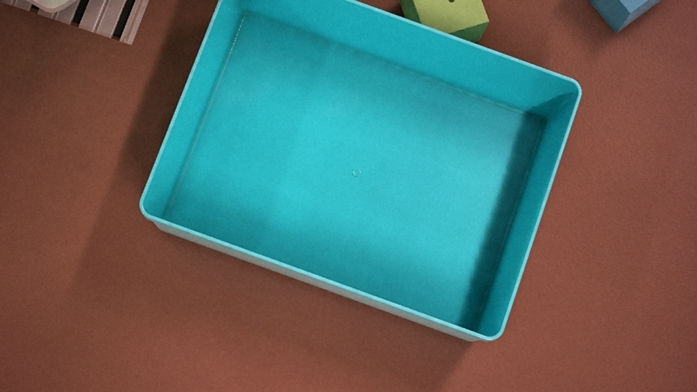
What's the camera's distance to the point at <22, 13>? Approximately 1.38 metres.
the camera and the point at <612, 47> less than 0.58 metres apart? (yes/no) No.
Tell me the distance from the viewpoint to the point at <629, 276>. Approximately 1.36 metres.
Give the 3D distance separating the point at <558, 242> and the turquoise bin at <335, 158>. Approximately 0.22 metres.
Can you measure the point at <22, 13> to the point at <257, 216>? Approximately 0.29 metres.
How far is the point at <612, 47> away from the point at <629, 276>? Approximately 0.22 metres.
